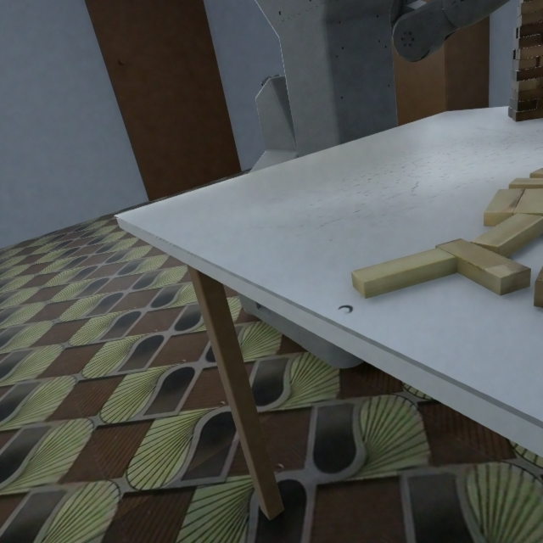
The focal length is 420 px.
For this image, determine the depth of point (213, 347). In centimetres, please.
57.2
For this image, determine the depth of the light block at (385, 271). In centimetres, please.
22.0
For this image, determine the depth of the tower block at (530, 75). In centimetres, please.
54.5
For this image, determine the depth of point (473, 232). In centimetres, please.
26.7
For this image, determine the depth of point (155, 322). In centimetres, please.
140.5
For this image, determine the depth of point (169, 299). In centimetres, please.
155.7
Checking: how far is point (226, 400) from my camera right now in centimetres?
98.1
